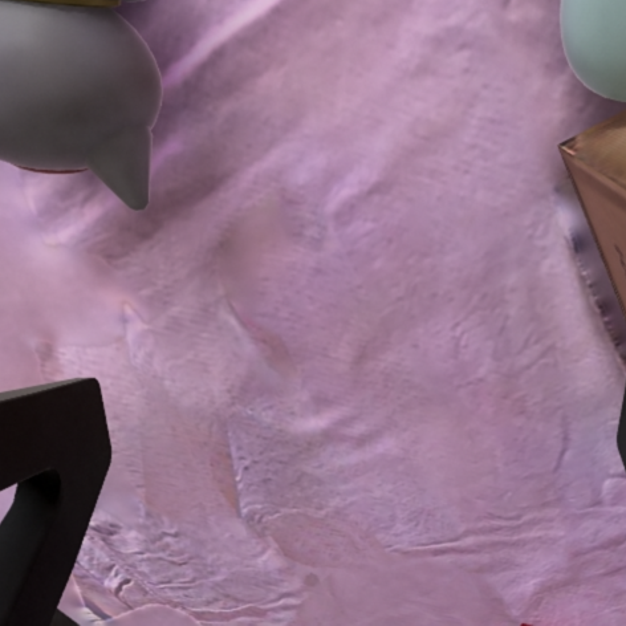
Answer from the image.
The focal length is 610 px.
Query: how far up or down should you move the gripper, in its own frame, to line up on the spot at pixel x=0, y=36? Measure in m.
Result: up by 0.053 m
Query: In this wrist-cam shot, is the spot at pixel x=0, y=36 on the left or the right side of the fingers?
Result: left
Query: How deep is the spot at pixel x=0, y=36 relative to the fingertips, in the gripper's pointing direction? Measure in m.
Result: 0.059 m
